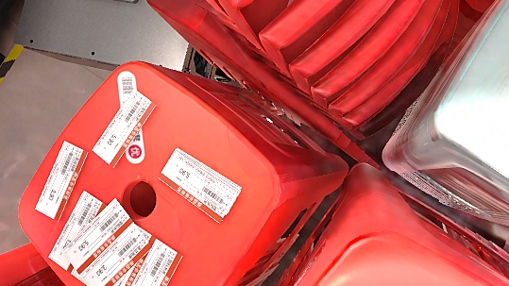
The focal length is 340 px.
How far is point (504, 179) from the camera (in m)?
0.35
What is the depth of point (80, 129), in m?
0.42
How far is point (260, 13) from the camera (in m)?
0.36
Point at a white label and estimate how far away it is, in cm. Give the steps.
Location: (131, 243)
Opposite edges: (104, 250), (126, 272)
Size in pixels = √((126 - 104)² + (272 - 250)²) = 31 px
Real size ≈ 3.8 cm
Depth = focal length · real size / size in pixels = 340 · 3.8 / 31 = 41.7 cm
